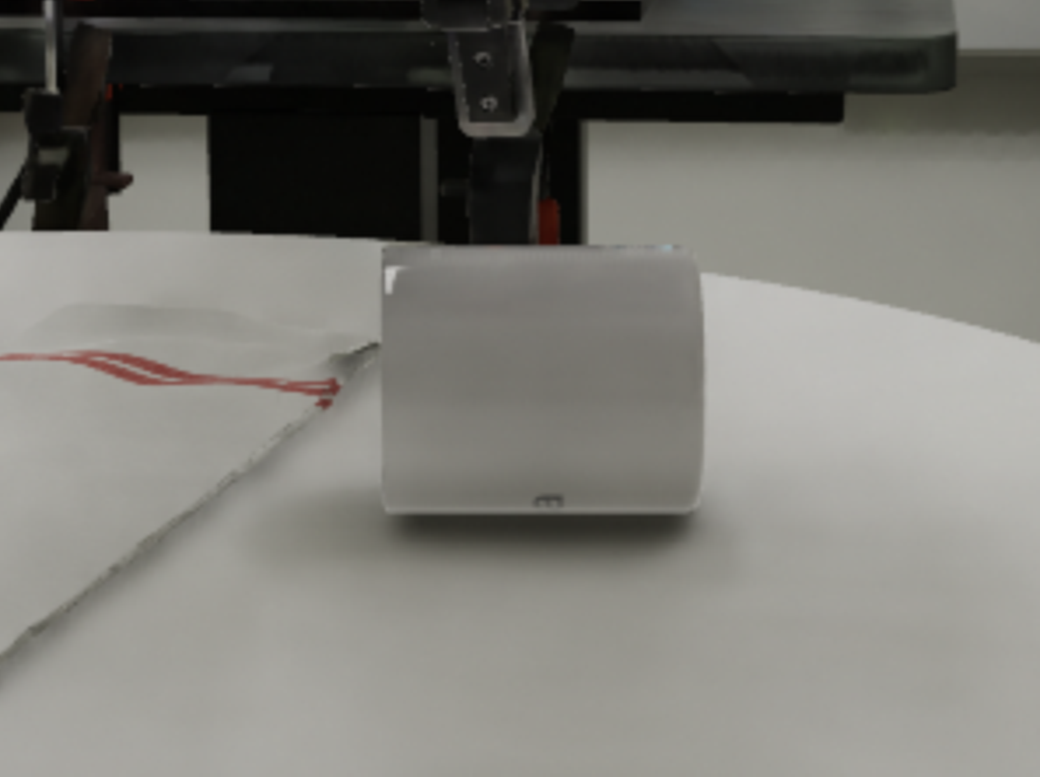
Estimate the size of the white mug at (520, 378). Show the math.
True span ≈ 9.6 cm
Edges: (382, 378), (706, 378)
Apparent span = 706 - 382 = 324 px
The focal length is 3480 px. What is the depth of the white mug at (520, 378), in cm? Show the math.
Distance from the camera = focal length * true span / apparent span = 3480 * 9.6 / 324 = 103.1 cm
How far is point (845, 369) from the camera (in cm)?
124.5
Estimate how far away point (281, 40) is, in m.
1.54
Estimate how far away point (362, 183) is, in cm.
166.3
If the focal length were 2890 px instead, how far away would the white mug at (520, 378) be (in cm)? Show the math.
Distance from the camera = focal length * true span / apparent span = 2890 * 9.6 / 324 = 85.6 cm
